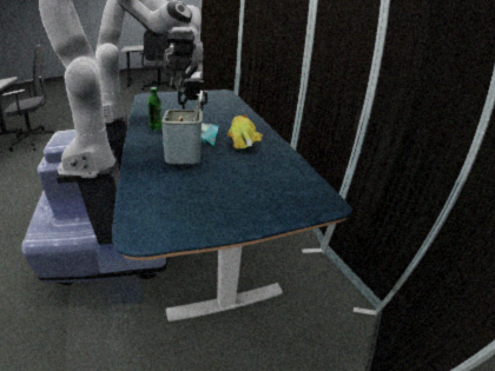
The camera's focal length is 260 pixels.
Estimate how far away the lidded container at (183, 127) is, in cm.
88.7
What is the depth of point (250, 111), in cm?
151.4
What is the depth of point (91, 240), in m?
0.974
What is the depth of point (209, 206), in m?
0.747
